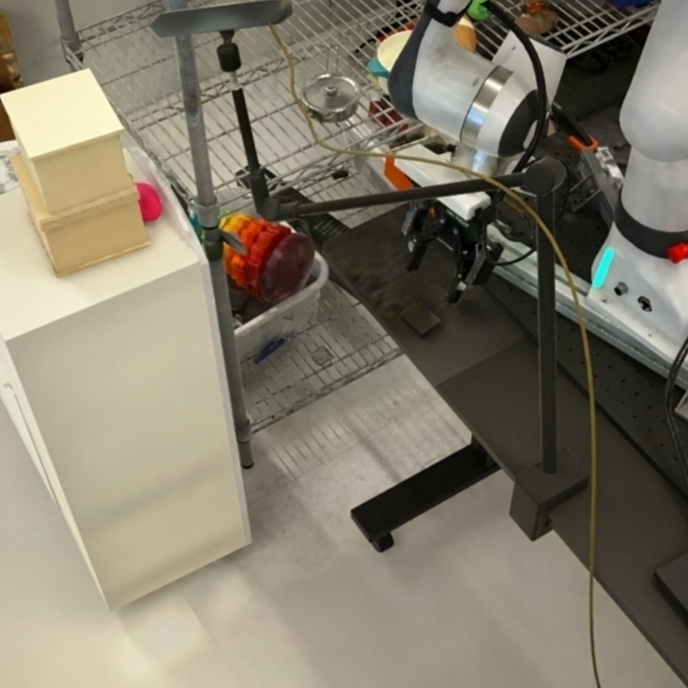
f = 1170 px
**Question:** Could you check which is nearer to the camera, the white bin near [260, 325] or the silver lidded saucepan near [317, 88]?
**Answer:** The silver lidded saucepan

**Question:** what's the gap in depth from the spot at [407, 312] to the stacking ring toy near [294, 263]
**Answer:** 0.64 m

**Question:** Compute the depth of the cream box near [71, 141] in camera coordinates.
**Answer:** 1.40 m

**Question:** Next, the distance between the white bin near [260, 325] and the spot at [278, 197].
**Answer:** 0.74 m

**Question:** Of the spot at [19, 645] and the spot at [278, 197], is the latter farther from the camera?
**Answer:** No

